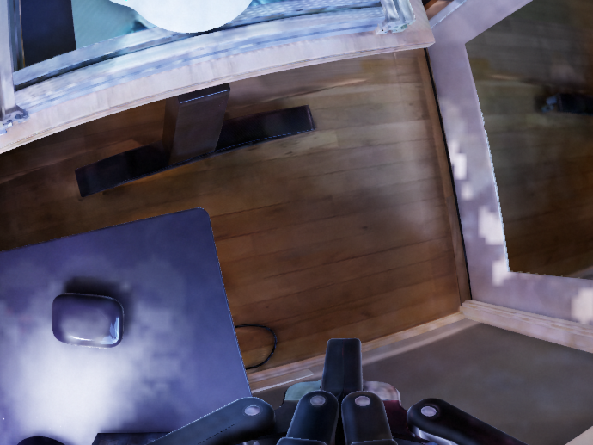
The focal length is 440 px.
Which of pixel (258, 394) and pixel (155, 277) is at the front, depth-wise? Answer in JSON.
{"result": "pixel (155, 277)"}
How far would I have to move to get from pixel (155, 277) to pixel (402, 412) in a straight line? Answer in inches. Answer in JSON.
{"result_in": 17.3}
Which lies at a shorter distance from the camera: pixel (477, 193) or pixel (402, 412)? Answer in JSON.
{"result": "pixel (402, 412)"}
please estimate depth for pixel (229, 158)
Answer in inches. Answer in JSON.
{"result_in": 46.6}
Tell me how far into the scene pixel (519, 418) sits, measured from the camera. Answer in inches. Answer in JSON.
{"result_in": 25.8}
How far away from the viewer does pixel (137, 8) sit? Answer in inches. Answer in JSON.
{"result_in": 15.1}
